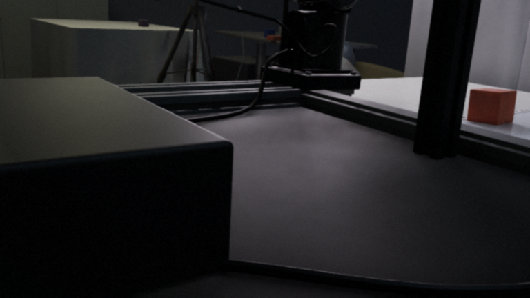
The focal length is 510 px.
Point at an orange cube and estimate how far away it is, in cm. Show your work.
Location: (500, 112)
Endpoints: (468, 103), (514, 108)
Size in the image = √((514 - 468)² + (108 - 103)²) = 46 px
Actual size ≈ 6.8 cm
Depth = focal length × actual size / size in the image = 510 × 6.8 / 46 = 75.4 cm
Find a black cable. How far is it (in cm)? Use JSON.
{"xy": [204, 119], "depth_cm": 58.9}
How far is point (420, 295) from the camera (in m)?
0.245
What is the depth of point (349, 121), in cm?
64.8
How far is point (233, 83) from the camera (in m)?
0.757
